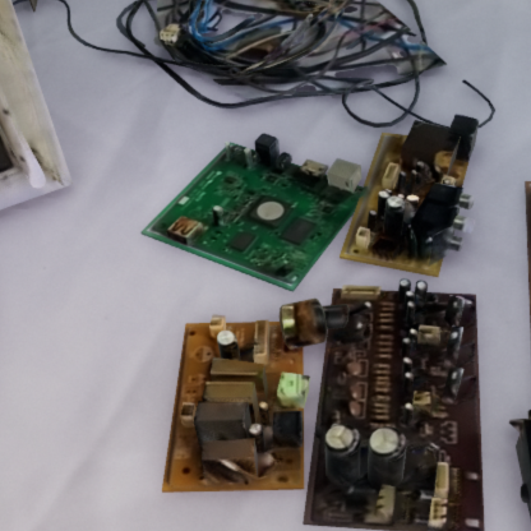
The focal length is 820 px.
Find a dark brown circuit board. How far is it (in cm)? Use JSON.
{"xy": [382, 392], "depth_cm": 39.3}
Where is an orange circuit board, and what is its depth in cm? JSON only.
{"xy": [243, 372], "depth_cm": 37.9}
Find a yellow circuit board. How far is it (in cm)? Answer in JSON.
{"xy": [402, 226], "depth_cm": 45.8}
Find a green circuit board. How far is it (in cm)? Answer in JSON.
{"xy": [254, 213], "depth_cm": 47.8}
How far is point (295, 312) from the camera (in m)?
0.40
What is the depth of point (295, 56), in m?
0.57
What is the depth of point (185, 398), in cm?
39.3
